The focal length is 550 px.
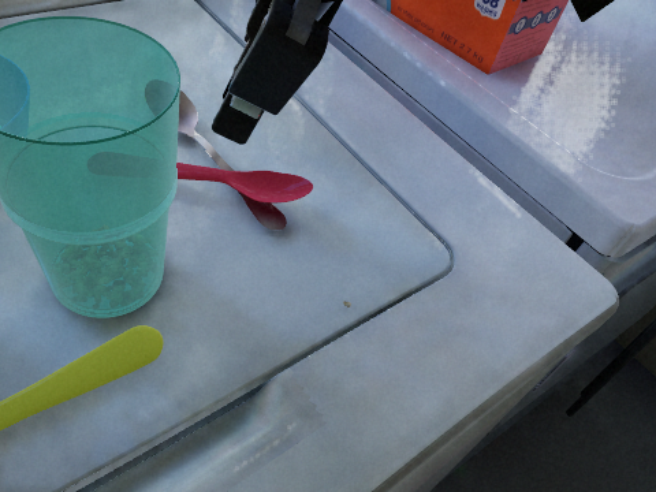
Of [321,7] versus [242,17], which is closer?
[321,7]

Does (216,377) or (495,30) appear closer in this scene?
(216,377)

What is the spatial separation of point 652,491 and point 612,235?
1.13 m

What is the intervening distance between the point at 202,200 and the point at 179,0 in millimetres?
307

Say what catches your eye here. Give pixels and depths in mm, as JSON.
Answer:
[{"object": "red spoon", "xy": [268, 186], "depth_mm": 396}, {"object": "green cup", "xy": [53, 127], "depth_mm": 279}, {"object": "yellow utensil", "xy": [79, 379], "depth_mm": 281}]

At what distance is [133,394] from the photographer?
11.43 inches

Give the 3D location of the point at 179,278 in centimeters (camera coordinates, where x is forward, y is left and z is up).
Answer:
(33.9, 9.2, -2.0)

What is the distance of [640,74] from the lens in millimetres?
647

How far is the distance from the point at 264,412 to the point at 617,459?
132.2cm

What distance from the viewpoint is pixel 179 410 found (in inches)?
11.48

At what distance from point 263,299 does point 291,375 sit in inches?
2.04

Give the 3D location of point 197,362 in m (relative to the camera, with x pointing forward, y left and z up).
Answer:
(0.309, 0.074, -0.066)

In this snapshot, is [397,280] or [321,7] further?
[397,280]

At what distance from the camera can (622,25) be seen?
0.73 meters

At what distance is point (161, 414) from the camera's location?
288 mm

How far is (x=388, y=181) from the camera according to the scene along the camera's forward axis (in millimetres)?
447

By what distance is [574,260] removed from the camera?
0.43 m

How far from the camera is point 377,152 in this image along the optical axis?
0.47 m
